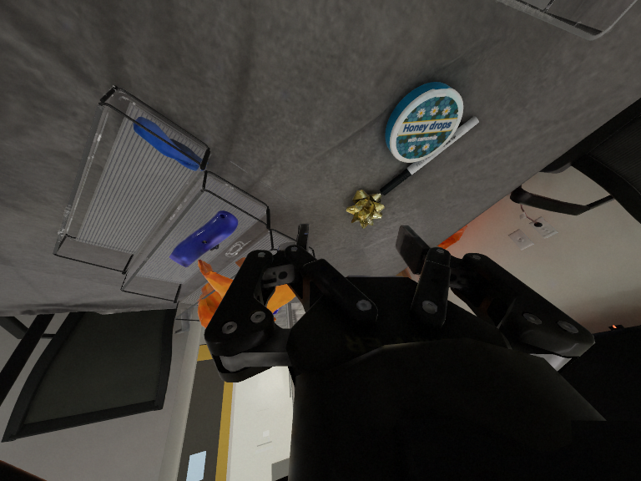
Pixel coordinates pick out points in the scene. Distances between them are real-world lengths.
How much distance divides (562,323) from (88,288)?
2.085 feet

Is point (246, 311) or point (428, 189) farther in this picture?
point (428, 189)

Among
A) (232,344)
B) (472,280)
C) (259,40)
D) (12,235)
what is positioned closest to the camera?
(232,344)

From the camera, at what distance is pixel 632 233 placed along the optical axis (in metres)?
0.89

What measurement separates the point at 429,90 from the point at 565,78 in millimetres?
175

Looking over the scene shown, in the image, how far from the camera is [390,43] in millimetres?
169

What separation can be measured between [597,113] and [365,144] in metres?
0.32

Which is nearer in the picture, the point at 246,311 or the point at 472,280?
the point at 246,311

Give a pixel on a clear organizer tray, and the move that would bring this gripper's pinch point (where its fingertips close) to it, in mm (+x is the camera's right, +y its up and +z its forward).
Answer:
(140, 179), offset (-230, 60, 47)

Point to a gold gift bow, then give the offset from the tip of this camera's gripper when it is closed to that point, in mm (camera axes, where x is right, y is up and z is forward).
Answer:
(369, 210), offset (50, 40, 139)

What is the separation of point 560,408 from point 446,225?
458 mm

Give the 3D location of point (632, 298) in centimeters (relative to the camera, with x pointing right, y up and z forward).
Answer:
(140.6, -26.2, 88.0)

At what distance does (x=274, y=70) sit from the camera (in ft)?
0.56

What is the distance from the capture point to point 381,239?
420 millimetres

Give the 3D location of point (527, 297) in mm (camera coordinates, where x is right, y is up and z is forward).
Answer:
(92, -25, 86)

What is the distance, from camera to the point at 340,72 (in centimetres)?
17.7

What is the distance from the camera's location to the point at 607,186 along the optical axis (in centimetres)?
64.8

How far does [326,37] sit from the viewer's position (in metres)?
0.16

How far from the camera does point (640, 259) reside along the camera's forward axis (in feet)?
2.85
